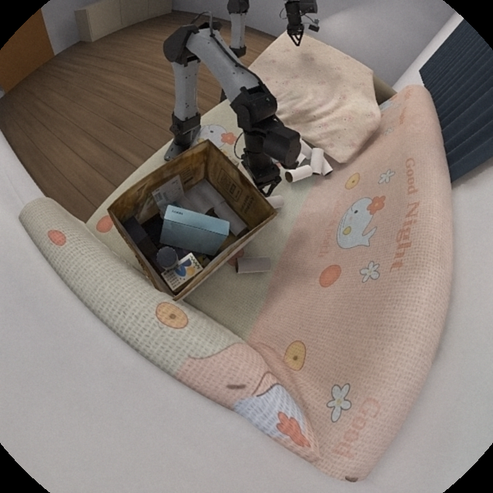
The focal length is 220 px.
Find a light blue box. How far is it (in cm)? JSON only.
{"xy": [180, 223], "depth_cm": 46.4}
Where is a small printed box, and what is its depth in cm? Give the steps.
Position in the image: (184, 268)
Opposite edges: (167, 283), (197, 261)
Size in pixels = √((197 − 167)² + (283 − 261)²) = 37 px
Physical size ≈ 8.3 cm
Depth = focal length × physical size ÷ size in pixels = 220 × 8.3 ÷ 37 = 49.4 cm
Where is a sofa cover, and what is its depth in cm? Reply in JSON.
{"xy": [408, 194], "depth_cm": 38.9}
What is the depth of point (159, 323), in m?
0.302
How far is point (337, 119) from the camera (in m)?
0.686
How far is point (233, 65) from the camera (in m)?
0.313
